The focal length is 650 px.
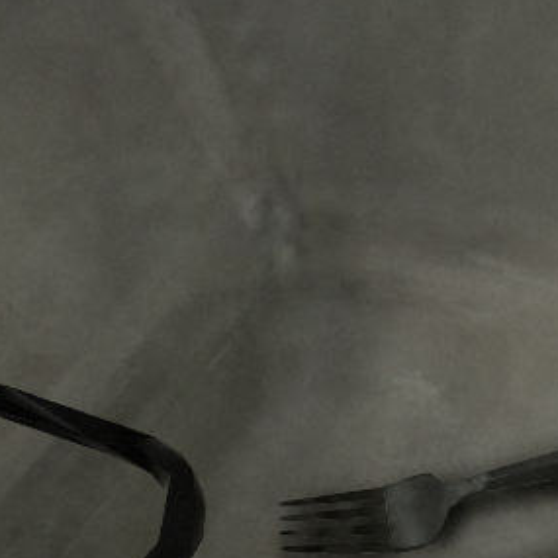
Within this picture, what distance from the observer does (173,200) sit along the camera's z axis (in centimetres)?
34.7

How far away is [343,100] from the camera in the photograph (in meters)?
0.311

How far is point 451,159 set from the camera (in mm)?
288

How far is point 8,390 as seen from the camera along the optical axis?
0.115 m

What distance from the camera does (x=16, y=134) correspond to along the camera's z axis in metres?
0.295

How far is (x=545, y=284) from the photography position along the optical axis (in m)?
0.272

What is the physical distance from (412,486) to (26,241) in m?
0.193

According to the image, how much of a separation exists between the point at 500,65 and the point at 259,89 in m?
0.132

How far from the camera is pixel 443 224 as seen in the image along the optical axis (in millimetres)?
307

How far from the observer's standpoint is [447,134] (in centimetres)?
28.3

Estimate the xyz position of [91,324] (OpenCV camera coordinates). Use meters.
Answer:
(-0.087, 0.023, 0.321)

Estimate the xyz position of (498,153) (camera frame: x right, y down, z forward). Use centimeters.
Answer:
(9.3, -5.2, 27.1)

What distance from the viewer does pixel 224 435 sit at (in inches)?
11.76

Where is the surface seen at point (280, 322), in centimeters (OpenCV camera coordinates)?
(0.2, 2.3, 33.9)
